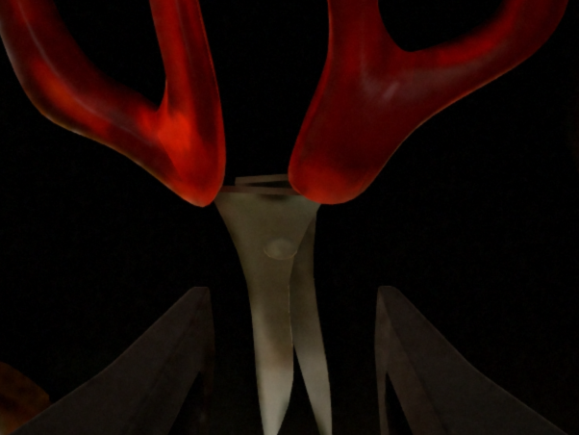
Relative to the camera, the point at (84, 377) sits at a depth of 16.9 centimetres.
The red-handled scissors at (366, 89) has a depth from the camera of 9.5 centimetres.
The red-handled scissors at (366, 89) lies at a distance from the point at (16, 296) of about 9.4 centimetres.
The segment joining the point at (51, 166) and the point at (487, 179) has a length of 7.8 centimetres.
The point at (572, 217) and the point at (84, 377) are 12.1 centimetres apart.
